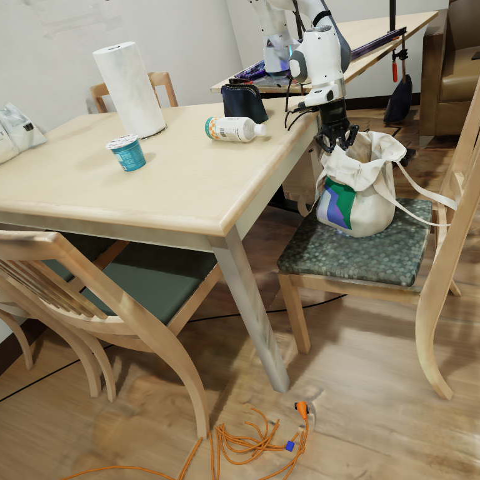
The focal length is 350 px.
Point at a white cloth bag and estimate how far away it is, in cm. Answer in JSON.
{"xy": [357, 199], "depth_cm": 96.9}
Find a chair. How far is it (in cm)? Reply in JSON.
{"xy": [144, 297], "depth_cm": 105.5}
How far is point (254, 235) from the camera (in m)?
1.950
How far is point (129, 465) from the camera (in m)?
1.130
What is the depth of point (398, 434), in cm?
103.5
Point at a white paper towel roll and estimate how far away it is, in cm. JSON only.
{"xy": [114, 65], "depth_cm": 108.8}
